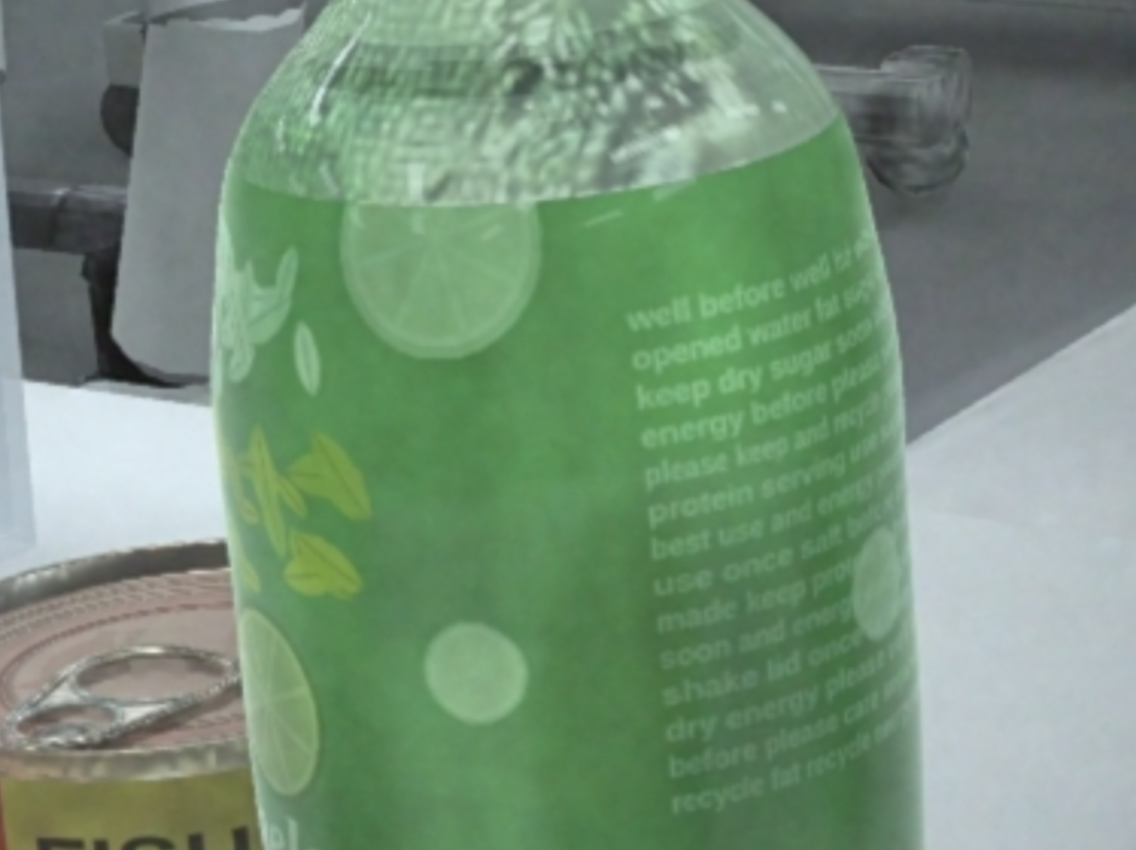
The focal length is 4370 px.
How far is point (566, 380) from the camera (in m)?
0.369
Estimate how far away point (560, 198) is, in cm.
36.8
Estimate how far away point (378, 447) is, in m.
0.374
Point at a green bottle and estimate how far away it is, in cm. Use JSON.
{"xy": [669, 283], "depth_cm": 37.0}
